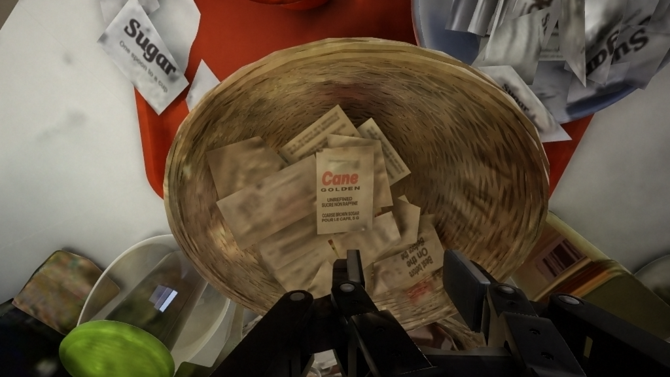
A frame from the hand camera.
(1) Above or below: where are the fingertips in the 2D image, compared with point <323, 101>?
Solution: Below
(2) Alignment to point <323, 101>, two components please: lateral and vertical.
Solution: Left: 4.3 cm and up: 9.4 cm
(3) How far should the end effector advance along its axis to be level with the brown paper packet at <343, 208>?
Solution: 5.6 cm
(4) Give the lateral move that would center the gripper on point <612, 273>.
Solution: Right: 15.5 cm
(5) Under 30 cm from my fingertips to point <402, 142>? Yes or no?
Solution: Yes
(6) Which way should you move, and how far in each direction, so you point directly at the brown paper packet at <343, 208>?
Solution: Left: 2.8 cm and up: 1.8 cm
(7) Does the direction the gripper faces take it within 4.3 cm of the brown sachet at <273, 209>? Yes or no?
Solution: No
